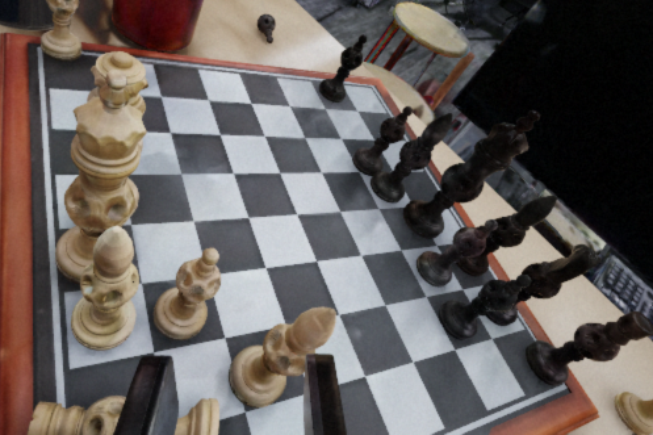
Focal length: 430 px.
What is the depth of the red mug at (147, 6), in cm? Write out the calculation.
Real span ≈ 8.1 cm
Endpoints: (112, 6), (202, 6)
Span in the image = 202 - 112 = 90 px
Distance = focal length · real span / span in the image = 430 · 8.1 / 90 = 38.7 cm
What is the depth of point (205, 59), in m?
0.40
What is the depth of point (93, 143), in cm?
16.4
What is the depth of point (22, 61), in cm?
31.5
